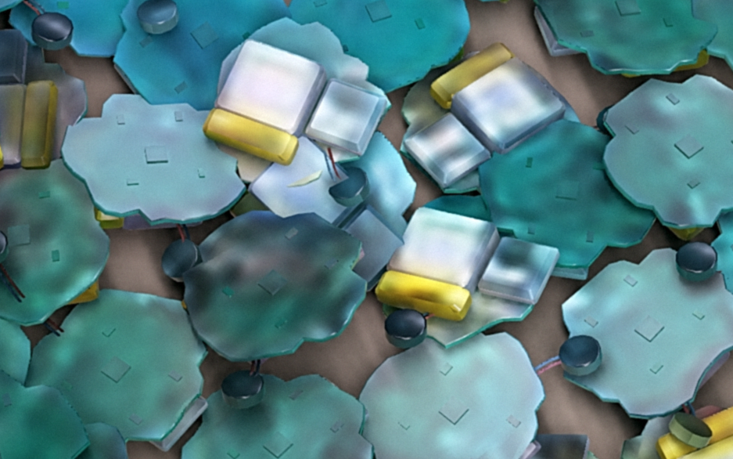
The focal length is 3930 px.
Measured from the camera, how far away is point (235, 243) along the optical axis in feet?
1.821

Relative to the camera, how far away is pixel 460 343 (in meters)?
0.554

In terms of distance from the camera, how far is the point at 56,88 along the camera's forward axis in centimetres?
56.6

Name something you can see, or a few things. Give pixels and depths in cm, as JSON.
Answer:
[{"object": "circuit board", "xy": [641, 11], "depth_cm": 57.7}]

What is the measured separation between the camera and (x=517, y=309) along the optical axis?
553mm

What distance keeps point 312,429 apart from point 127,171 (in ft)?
0.153

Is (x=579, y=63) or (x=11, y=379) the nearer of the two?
(x=11, y=379)

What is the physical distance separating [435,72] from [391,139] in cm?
1.2

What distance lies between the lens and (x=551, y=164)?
1.860 ft

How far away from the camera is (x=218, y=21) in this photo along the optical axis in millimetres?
573

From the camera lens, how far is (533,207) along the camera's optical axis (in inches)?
22.15

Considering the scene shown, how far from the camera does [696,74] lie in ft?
1.882

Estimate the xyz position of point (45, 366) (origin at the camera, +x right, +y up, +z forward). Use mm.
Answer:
(-45, -19, 552)

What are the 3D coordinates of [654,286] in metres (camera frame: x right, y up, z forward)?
(0.041, -0.008, 0.559)

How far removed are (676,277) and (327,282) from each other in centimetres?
5.1
